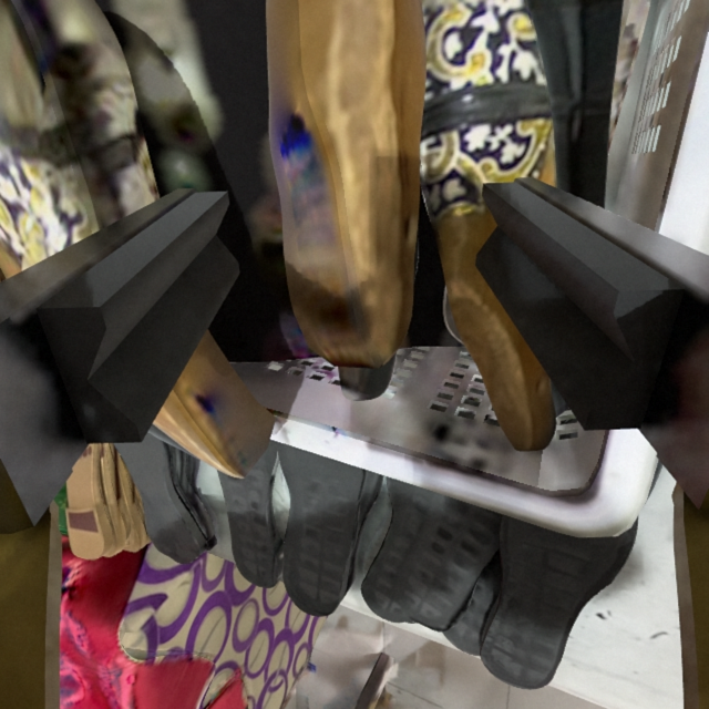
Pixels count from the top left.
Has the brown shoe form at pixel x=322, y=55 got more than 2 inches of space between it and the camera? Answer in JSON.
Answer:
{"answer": true}
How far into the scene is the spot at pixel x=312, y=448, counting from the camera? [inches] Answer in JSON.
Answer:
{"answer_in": 10.0}
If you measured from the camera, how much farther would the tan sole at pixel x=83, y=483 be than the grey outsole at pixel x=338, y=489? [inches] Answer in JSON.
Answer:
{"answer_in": 5.1}
